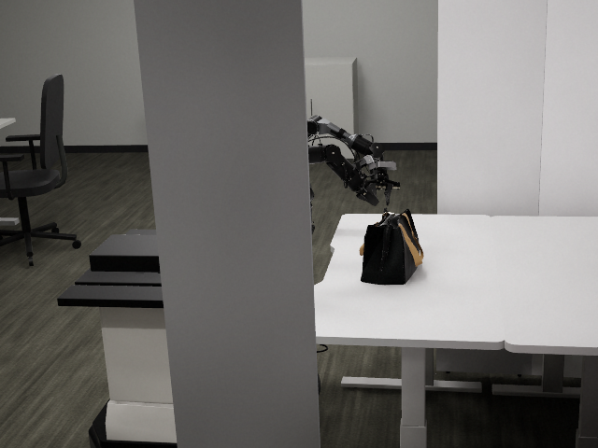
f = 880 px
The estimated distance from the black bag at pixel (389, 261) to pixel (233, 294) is 3.3ft.
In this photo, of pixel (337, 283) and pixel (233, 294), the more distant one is pixel (337, 283).
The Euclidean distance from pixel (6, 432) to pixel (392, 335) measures 6.1ft.
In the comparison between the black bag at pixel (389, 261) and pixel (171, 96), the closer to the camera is pixel (171, 96).
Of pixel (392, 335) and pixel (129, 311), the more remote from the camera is pixel (129, 311).
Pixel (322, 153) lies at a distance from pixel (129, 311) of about 3.0ft.
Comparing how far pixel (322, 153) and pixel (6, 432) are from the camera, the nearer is pixel (322, 153).
